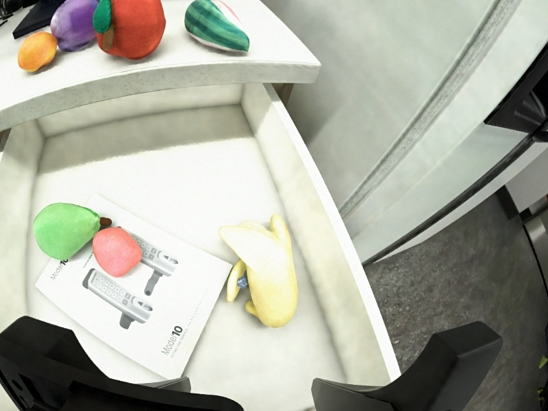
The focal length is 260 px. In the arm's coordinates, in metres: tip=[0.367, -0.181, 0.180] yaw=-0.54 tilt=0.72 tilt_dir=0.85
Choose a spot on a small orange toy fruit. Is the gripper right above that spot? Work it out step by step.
Small orange toy fruit: at (29, 58)
Going straight down, the gripper lands at: (231, 364)
Offset right in the picture ≈ -0.257 m
Offset up in the picture ≈ 0.253 m
Picture right, in the arm's axes = (cos(yaw), sin(yaw)) = (cos(-0.54), sin(-0.54)) = (0.858, -0.514)
Picture up, in the arm's axes = (-sin(yaw), cos(yaw)) = (0.514, 0.858)
Move = offset right × picture right + offset up × picture up = -0.257 × (0.858, -0.514) + 0.253 × (0.514, 0.858) = (-0.090, 0.349) m
Goal = tip + move = (0.367, -0.181) + (-0.090, 0.349) = (0.277, 0.168) m
Length of the move = √((-0.090)² + 0.349²) = 0.360 m
Lined up (within 0.02 m)? 0.360 ≥ 0.02, so no
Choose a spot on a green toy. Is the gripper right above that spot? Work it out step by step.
Green toy: at (61, 232)
Going straight down, the gripper lands at: (231, 364)
Offset right in the picture ≈ -0.199 m
Offset up in the picture ≈ 0.115 m
Picture right, in the arm's axes = (cos(yaw), sin(yaw)) = (cos(-0.54), sin(-0.54)) = (0.858, -0.514)
Picture up, in the arm's axes = (-sin(yaw), cos(yaw)) = (0.514, 0.858)
Move = offset right × picture right + offset up × picture up = -0.199 × (0.858, -0.514) + 0.115 × (0.514, 0.858) = (-0.112, 0.201) m
Goal = tip + move = (0.367, -0.181) + (-0.112, 0.201) = (0.255, 0.020) m
Length of the move = √((-0.112)² + 0.201²) = 0.230 m
Lined up (within 0.02 m)? 0.230 ≥ 0.02, so no
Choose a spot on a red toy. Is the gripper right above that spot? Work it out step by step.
Red toy: at (110, 258)
Going straight down, the gripper lands at: (231, 364)
Offset right in the picture ≈ -0.131 m
Offset up in the picture ≈ 0.096 m
Picture right, in the arm's axes = (cos(yaw), sin(yaw)) = (cos(-0.54), sin(-0.54)) = (0.858, -0.514)
Picture up, in the arm's axes = (-sin(yaw), cos(yaw)) = (0.514, 0.858)
Move = offset right × picture right + offset up × picture up = -0.131 × (0.858, -0.514) + 0.096 × (0.514, 0.858) = (-0.063, 0.150) m
Goal = tip + move = (0.367, -0.181) + (-0.063, 0.150) = (0.304, -0.031) m
Length of the move = √((-0.063)² + 0.150²) = 0.163 m
Lined up (within 0.02 m)? 0.163 ≥ 0.02, so no
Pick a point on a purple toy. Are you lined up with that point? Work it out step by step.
Purple toy: at (79, 21)
Going straight down, the gripper lands at: (231, 364)
Offset right in the picture ≈ -0.208 m
Offset up in the picture ≈ 0.297 m
Picture right, in the arm's axes = (cos(yaw), sin(yaw)) = (cos(-0.54), sin(-0.54)) = (0.858, -0.514)
Picture up, in the arm's axes = (-sin(yaw), cos(yaw)) = (0.514, 0.858)
Move = offset right × picture right + offset up × picture up = -0.208 × (0.858, -0.514) + 0.297 × (0.514, 0.858) = (-0.026, 0.362) m
Goal = tip + move = (0.367, -0.181) + (-0.026, 0.362) = (0.341, 0.181) m
Length of the move = √((-0.026)² + 0.362²) = 0.363 m
Lined up (within 0.02 m)? 0.363 ≥ 0.02, so no
